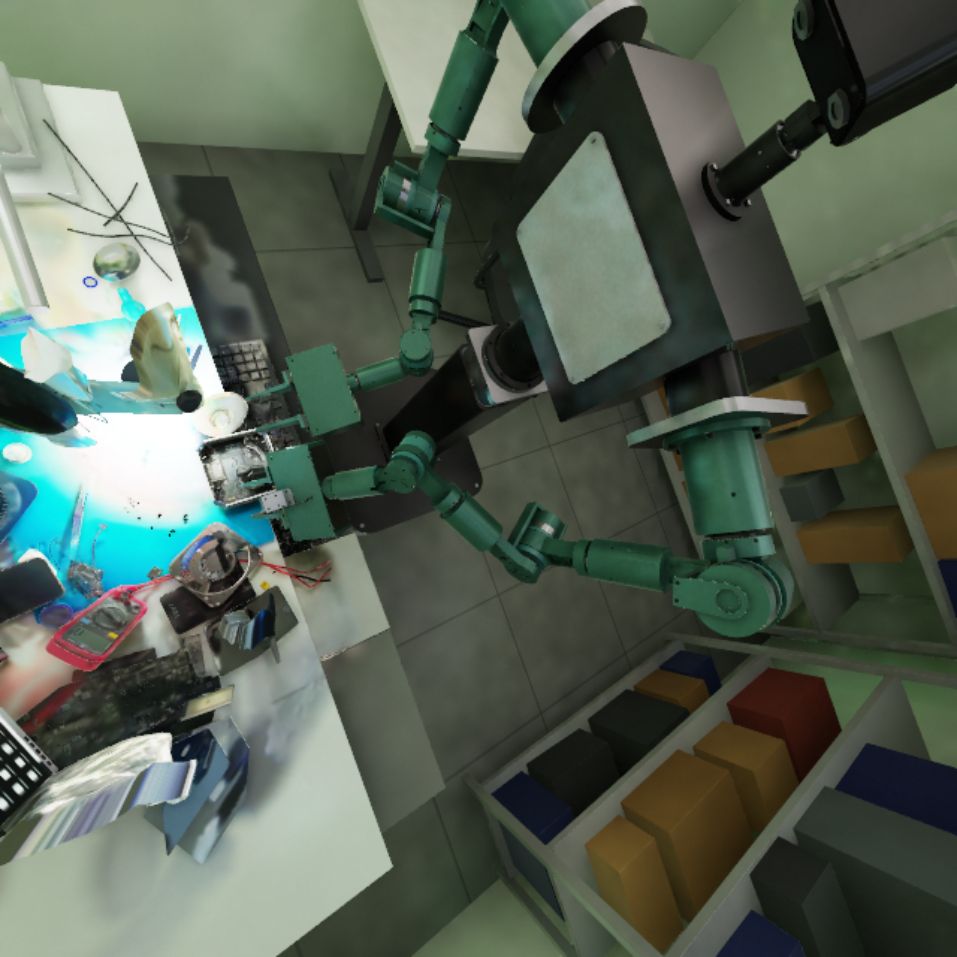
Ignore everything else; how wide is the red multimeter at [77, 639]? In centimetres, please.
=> approximately 7.3 cm
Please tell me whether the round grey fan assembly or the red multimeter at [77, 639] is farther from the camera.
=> the round grey fan assembly
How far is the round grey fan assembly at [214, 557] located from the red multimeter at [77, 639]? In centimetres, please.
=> approximately 21.1 cm
